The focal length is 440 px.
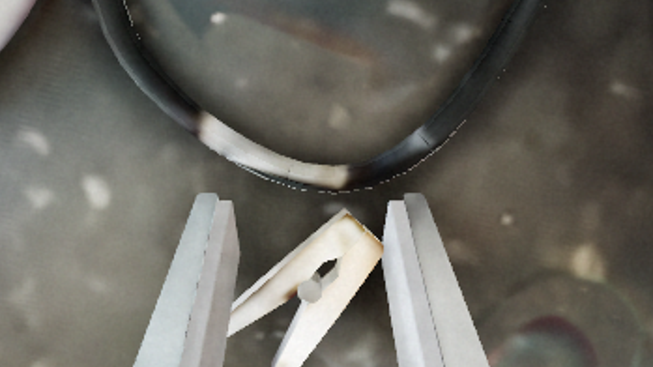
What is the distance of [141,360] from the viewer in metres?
0.07

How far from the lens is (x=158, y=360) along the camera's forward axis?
65 millimetres

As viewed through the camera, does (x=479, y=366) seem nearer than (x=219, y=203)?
Yes

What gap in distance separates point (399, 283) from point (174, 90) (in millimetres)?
68

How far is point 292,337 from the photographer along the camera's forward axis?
0.10 meters

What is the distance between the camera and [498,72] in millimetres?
108

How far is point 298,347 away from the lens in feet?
0.33

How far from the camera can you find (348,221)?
3.89 inches

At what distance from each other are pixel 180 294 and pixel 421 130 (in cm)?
6.8

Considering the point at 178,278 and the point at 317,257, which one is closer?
the point at 178,278

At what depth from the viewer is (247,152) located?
4.20 inches

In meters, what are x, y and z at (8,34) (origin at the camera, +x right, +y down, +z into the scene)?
(-0.078, -0.037, 0.105)

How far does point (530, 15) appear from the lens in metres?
0.10

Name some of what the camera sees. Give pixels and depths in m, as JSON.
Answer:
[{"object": "black cord", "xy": [532, 8], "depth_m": 0.105}, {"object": "clothes peg", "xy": [324, 242], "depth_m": 0.099}]

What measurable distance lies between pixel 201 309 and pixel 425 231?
4.3cm

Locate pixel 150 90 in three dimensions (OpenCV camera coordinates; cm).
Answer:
(-4.2, -2.2, 10.3)

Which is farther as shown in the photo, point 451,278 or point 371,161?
point 371,161

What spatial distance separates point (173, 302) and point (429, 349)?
1.63 inches
